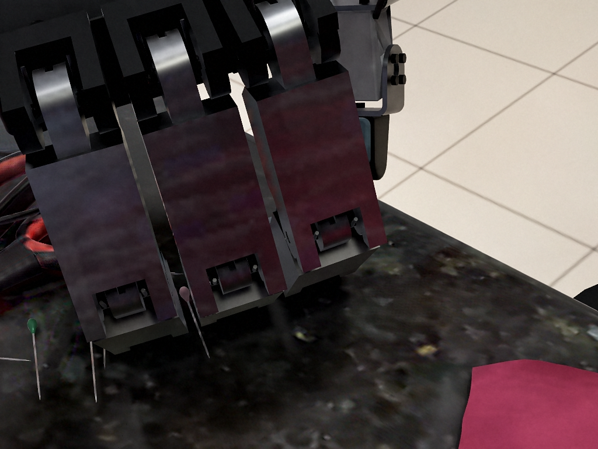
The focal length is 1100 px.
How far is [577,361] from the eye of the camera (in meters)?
0.35

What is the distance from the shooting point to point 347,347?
37.3 cm

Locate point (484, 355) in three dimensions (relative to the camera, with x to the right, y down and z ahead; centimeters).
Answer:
(6.0, 4.3, 35.8)

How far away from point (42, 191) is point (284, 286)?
7.4 centimetres

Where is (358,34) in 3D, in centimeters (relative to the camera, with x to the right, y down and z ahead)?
(2.2, -7.1, 41.1)

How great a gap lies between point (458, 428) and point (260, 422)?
0.208 feet

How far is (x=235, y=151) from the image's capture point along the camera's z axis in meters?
0.30

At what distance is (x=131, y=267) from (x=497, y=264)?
0.481 ft

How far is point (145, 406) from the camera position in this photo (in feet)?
1.21

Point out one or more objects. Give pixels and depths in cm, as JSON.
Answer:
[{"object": "thin dark cable", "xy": [17, 216], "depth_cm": 43.2}]

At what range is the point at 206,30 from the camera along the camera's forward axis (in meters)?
0.29

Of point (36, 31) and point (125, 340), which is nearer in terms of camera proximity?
point (36, 31)

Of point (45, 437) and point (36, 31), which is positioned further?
point (45, 437)

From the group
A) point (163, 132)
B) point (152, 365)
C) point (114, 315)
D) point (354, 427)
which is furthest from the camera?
point (152, 365)

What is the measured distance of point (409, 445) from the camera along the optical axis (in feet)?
1.10

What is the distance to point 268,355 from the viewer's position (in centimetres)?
37.7

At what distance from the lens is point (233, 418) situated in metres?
0.36

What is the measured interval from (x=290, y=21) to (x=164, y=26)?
3.6 cm
